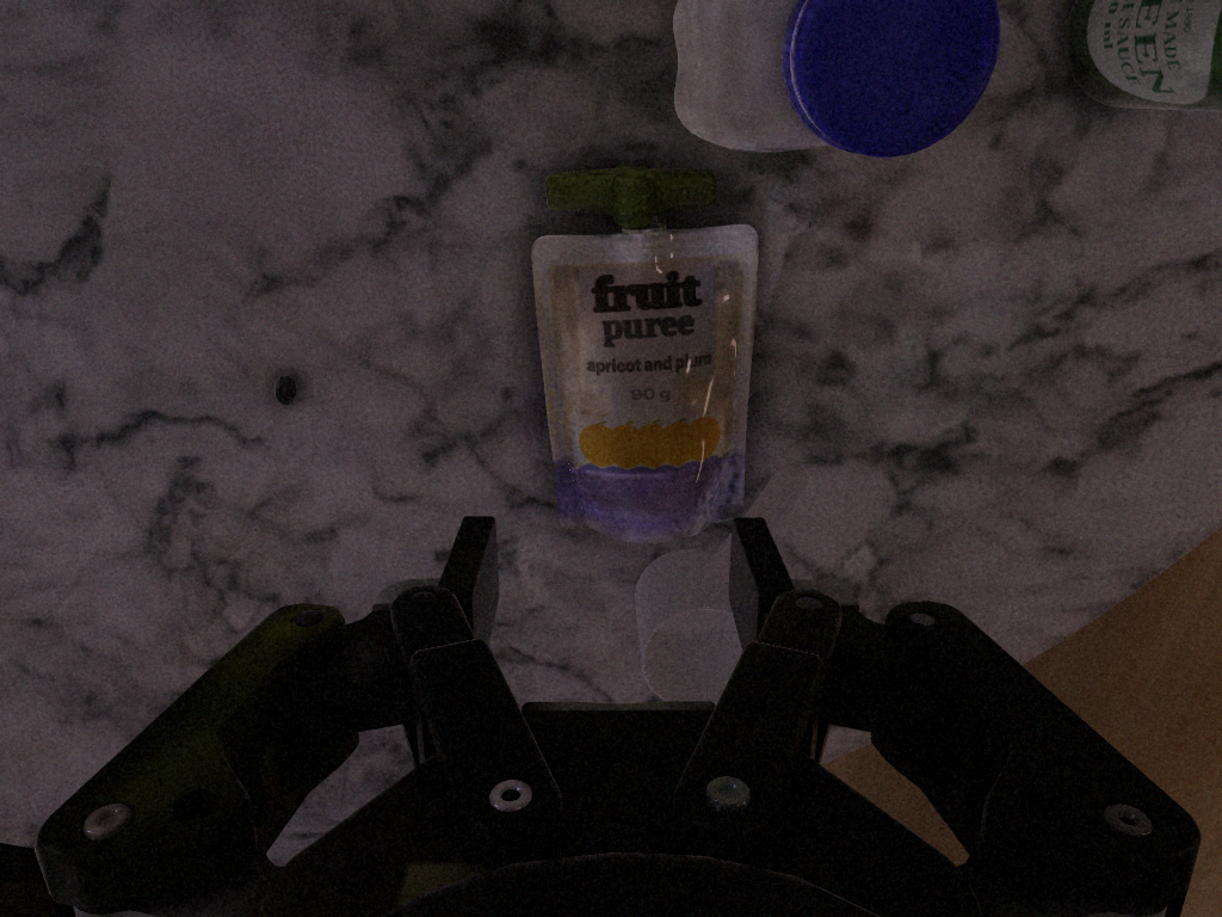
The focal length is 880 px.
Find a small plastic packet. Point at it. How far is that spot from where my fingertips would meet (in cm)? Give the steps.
Where the fingertips would meet: pixel (615, 549), depth ≈ 20.5 cm
Small plastic packet: pixel (617, 400), depth ≈ 30.9 cm
Forward = object depth - fingertip depth = 30.9 - 20.5 = 10.4 cm
Right of the fingertips ≈ 0.1 cm
Down from the fingertips ≈ -4.2 cm
Distance = √(forward² + right² + down²) = √(10.4² + 0.1² + (-4.2)²) = 11.2 cm
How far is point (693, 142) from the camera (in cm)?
30.1
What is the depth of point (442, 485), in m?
0.348
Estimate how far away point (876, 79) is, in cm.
16.9
